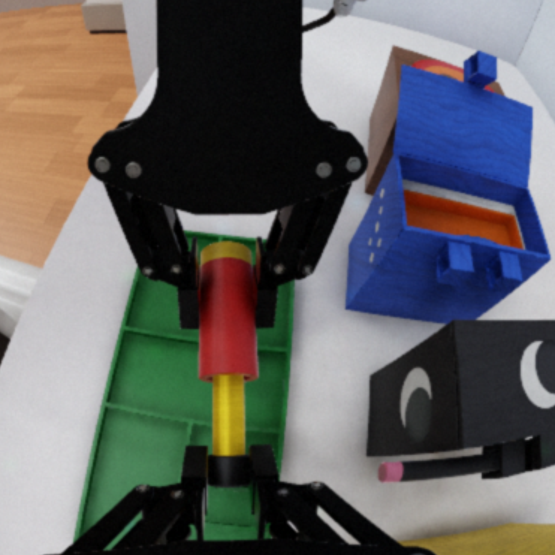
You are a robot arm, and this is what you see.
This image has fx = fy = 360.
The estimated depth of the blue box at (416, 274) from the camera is 201 mm.
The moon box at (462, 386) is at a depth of 130 mm.
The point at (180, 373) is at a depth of 215 mm.
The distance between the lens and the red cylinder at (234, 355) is 131 mm.
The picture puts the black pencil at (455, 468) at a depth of 123 mm.
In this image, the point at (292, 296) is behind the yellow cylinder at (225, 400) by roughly 114 mm.
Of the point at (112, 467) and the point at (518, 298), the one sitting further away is the point at (518, 298).
